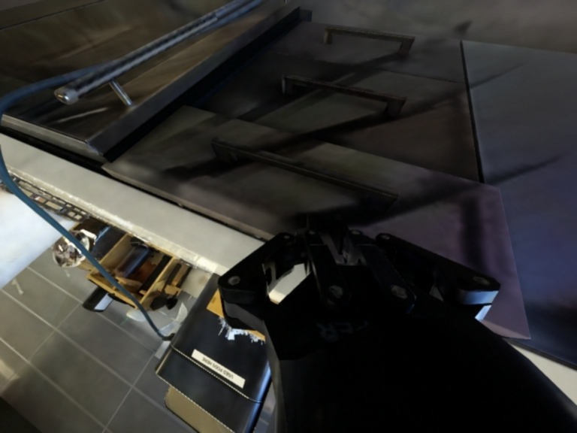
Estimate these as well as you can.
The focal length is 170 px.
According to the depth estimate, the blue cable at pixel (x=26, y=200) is 25.6 cm from the camera.
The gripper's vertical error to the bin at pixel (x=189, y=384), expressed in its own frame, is 35.9 cm down.
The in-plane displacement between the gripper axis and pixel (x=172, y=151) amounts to 19.0 cm to the left and 6.2 cm up.
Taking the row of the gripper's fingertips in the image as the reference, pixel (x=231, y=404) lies below it.
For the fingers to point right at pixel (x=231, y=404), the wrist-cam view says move down.
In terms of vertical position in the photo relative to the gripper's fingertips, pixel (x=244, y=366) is further down.
